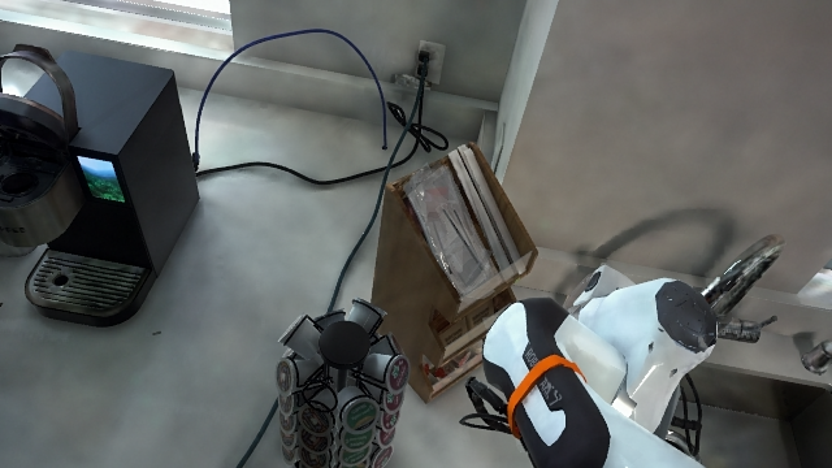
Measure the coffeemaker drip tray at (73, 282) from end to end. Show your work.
Real size ≈ 20.6 cm
Edges: (27, 278), (144, 301)
Size in pixels = √((144 - 27)² + (301 - 278)²) = 119 px
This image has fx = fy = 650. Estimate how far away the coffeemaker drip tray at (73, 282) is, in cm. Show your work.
Distance from the camera = focal length × real size / size in pixels = 650 × 20.6 / 119 = 112.5 cm
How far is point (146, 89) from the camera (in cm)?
110.5
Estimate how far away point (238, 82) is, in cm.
158.1
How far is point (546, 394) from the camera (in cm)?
48.3
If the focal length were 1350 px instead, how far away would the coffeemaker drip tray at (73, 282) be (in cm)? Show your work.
Distance from the camera = focal length × real size / size in pixels = 1350 × 20.6 / 119 = 233.7 cm
